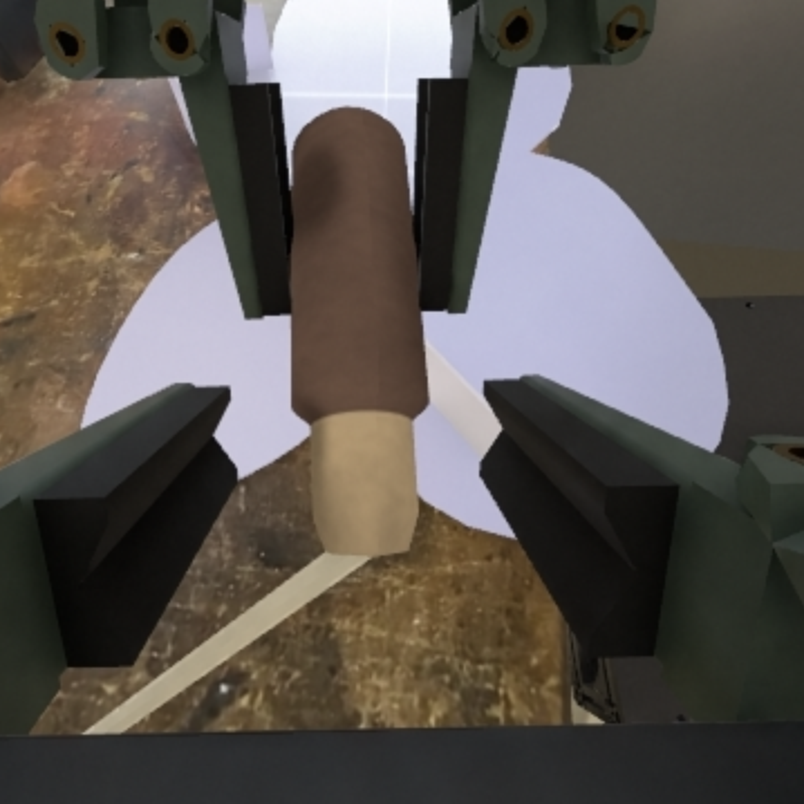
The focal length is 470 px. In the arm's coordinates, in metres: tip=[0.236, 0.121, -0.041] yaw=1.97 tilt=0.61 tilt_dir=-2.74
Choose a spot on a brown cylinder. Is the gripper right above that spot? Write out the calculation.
Brown cylinder: at (339, 256)
Going straight down, the gripper lands at: (359, 450)
Offset right in the image ≈ -0.004 m
Offset up in the image ≈ 0.041 m
Image right, in the arm's axes = (cos(yaw), sin(yaw)) = (cos(1.97), sin(1.97)) = (-0.389, 0.921)
Image up, in the arm's axes = (-sin(yaw), cos(yaw)) = (-0.921, -0.389)
Move = offset right * image right + offset up * image up = -0.004 * (-0.389, 0.921) + 0.041 * (-0.921, -0.389) = (-0.036, -0.020) m
Goal = tip + move = (0.236, 0.121) + (-0.036, -0.020) = (0.200, 0.101) m
Distance to move = sqrt((-0.036)^2 + (-0.020)^2) = 0.041 m
Lined up (within 0.02 m)? 0.041 >= 0.02, so no
